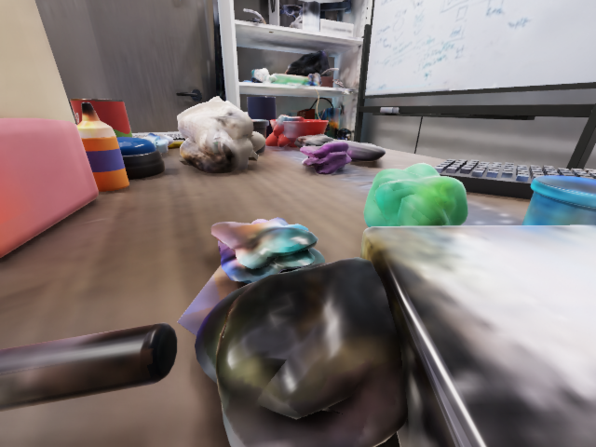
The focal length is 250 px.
Q1. the depth at the spot at (334, 400), in m? Just the number.
A1. 0.061

Q2. delta depth the cream bag at (223, 138) vs the spot at (78, 246), in m? Just the number.
A2. 0.180

Q3. Which has the larger distance to the camera, the dark cylindrical rod at (120, 349) or the spot at (566, 205)?
A3. spot at (566, 205)

Q4. which one is more distant the spot at (467, 319) or the spot at (394, 185)
A4. spot at (394, 185)

Q5. Determine the distance from the cream bag at (223, 138) to the spot at (69, 60). Give it in m. Just the number.
A5. 1.834

Q6. Given the spot at (69, 60) and the spot at (448, 353), return the one closer to the camera.
A6. spot at (448, 353)

